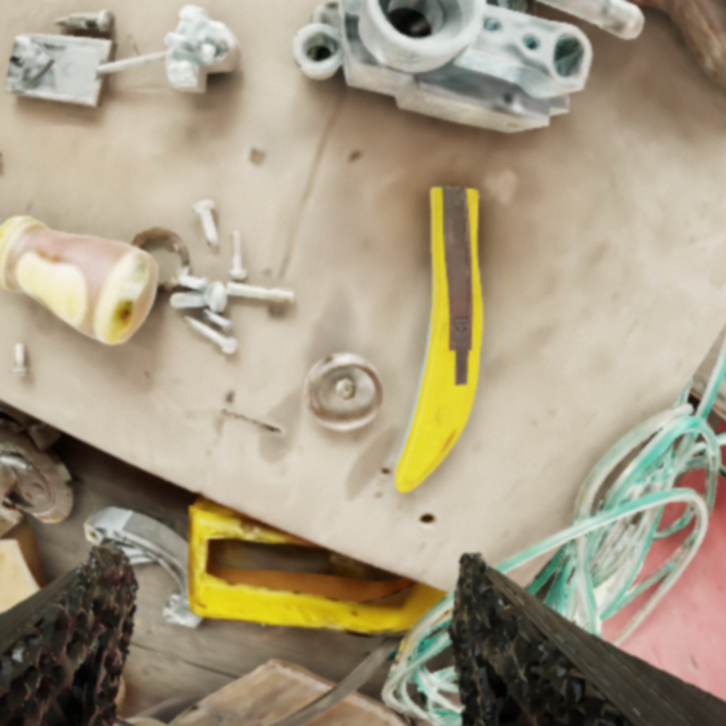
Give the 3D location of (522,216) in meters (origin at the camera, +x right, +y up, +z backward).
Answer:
(0.055, 0.051, -0.165)

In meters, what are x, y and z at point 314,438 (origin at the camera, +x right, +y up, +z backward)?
(-0.018, -0.029, -0.189)

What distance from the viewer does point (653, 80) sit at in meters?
0.148

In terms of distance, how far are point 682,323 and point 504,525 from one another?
0.116 m

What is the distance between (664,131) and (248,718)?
38.0 cm

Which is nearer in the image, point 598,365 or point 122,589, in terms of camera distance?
point 122,589

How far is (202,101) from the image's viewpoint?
0.145 meters

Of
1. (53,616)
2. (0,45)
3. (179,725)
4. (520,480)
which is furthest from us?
(179,725)

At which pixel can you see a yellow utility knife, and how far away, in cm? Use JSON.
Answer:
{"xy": [450, 256], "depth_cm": 15.7}

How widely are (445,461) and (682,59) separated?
188 mm

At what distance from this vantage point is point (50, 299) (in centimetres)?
13.3

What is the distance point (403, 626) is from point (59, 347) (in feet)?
0.841

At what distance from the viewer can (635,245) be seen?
170 millimetres

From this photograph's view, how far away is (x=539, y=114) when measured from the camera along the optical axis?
4.78 inches

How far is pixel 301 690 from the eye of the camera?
0.938 ft

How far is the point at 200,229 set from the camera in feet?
0.523

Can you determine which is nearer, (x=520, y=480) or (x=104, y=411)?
(x=104, y=411)

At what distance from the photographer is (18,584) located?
219 mm
